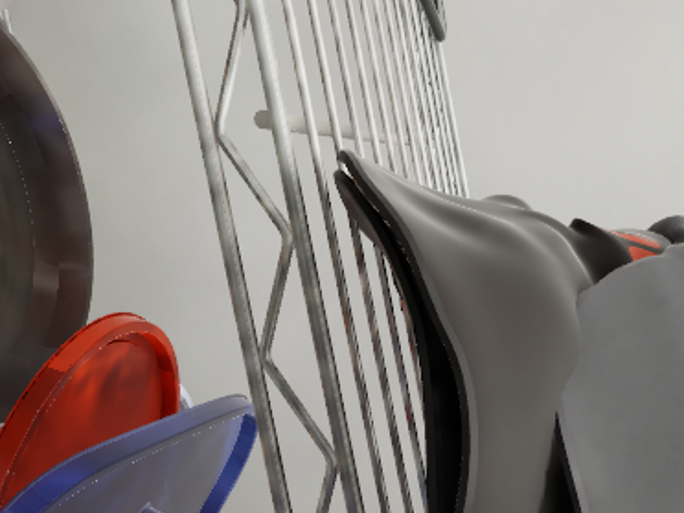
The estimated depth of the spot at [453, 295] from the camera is 7.2 inches.
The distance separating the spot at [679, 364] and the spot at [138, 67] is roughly 30.6 inches.
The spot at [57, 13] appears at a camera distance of 36.4 inches.
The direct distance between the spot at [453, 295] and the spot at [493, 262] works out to 1.1 inches.
